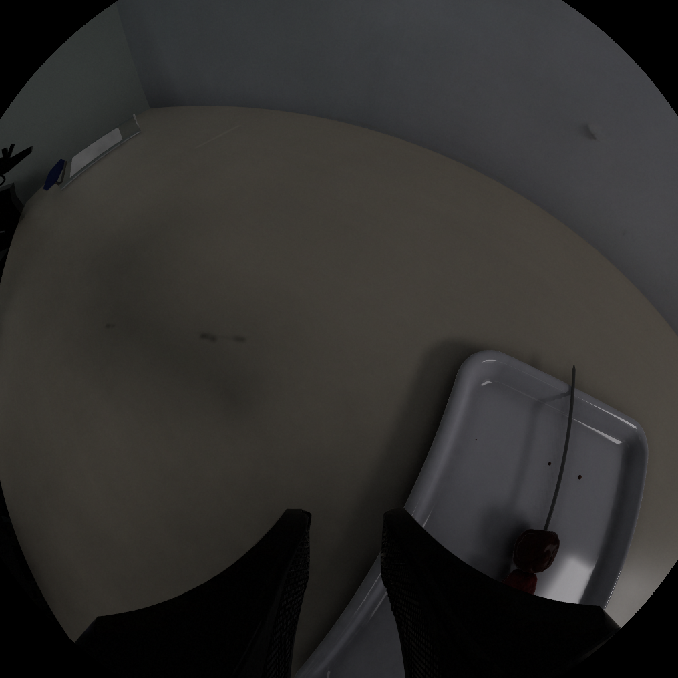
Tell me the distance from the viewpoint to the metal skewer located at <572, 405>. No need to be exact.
13 cm
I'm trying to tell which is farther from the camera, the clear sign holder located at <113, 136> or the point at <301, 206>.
the clear sign holder located at <113, 136>
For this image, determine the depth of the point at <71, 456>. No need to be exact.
14 cm
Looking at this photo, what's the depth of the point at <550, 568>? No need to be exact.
10 cm
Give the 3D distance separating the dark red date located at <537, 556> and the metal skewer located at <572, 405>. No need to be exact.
9 cm
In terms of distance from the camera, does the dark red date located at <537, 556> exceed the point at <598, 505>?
no
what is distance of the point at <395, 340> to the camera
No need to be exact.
18 cm
